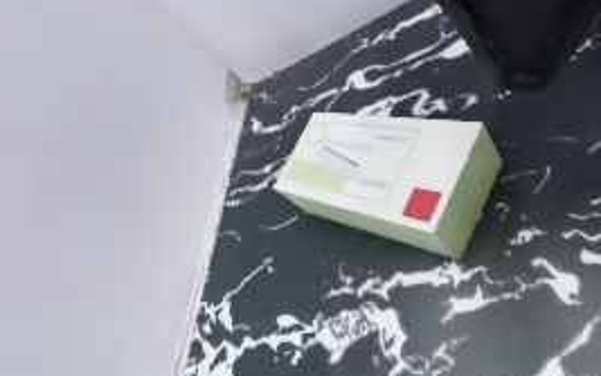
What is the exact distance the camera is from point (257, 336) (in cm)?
23.2

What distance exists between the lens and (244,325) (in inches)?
9.63

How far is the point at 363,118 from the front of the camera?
0.702ft

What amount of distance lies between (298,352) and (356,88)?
18.1cm

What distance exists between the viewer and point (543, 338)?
0.432 ft

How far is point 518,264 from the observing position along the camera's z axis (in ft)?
0.497

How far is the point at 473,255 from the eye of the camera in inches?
6.57

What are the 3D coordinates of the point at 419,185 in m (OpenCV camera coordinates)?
(0.053, 0.000, 0.167)

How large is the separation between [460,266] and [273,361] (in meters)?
0.116

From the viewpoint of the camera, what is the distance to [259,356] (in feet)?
0.733

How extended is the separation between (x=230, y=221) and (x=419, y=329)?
0.180m

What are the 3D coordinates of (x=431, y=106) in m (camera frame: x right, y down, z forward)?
(0.079, -0.047, 0.230)

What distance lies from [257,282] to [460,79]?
17.4 cm

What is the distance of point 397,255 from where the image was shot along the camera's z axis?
0.195 metres

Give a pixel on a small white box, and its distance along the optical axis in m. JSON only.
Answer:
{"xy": [377, 156], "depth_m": 0.193}
